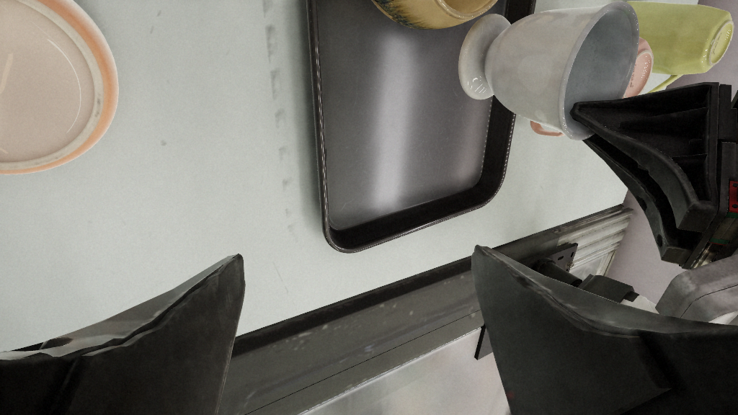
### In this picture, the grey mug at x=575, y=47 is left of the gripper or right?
Hmm, right.

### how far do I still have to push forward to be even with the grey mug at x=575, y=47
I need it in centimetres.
Looks like 13.2 centimetres.

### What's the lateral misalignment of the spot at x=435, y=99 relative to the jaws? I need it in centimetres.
8.2 centimetres to the right to line up with the spot at x=435, y=99.

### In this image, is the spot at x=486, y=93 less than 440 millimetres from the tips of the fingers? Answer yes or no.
yes

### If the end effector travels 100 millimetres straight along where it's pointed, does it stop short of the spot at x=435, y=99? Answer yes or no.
yes

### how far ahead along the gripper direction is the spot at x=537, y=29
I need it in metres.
Approx. 0.168 metres.

